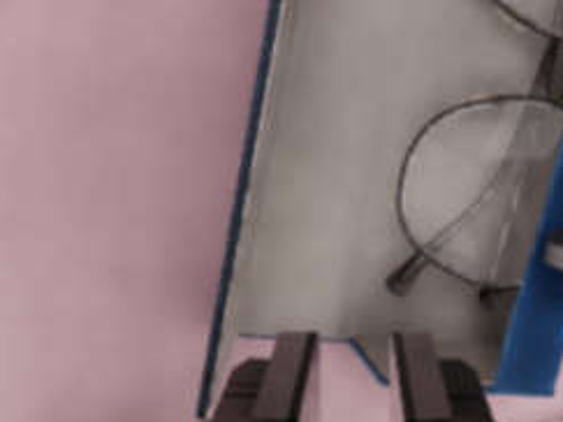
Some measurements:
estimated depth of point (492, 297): 247 millimetres
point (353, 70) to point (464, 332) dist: 88 millimetres
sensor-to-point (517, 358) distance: 238 millimetres
